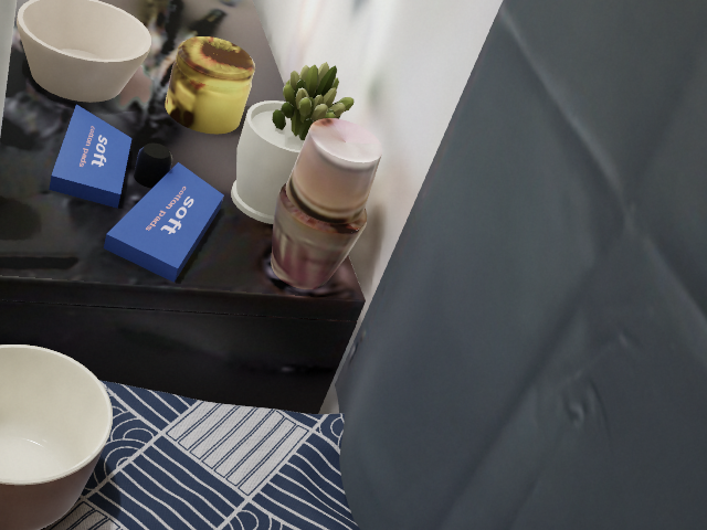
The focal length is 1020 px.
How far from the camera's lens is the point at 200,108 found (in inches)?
33.01

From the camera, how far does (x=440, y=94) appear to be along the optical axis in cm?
66.3

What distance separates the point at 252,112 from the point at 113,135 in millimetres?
114

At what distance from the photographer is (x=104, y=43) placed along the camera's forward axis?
2.871 feet

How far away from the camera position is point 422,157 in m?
0.679

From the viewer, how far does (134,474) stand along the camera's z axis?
0.649 meters

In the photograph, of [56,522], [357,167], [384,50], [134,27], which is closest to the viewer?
[56,522]

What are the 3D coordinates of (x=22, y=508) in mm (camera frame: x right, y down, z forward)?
(-182, 134, 557)

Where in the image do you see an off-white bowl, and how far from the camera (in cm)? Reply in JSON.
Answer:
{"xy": [56, 43], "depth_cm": 86.2}

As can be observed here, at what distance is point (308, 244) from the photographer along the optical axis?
27.44 inches

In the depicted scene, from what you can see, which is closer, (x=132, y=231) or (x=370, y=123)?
(x=132, y=231)

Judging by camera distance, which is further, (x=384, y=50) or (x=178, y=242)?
(x=384, y=50)

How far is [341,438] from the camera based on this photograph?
0.719 metres

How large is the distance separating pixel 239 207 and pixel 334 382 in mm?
155

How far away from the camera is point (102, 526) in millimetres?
604

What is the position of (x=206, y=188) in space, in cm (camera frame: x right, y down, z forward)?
(-11.2, -5.8, 76.9)

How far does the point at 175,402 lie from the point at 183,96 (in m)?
0.269

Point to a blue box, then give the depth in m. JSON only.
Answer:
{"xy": [192, 201], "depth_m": 0.751}

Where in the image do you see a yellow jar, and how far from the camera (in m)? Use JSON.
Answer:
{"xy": [191, 99], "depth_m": 0.835}

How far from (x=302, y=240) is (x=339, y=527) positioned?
0.630 ft
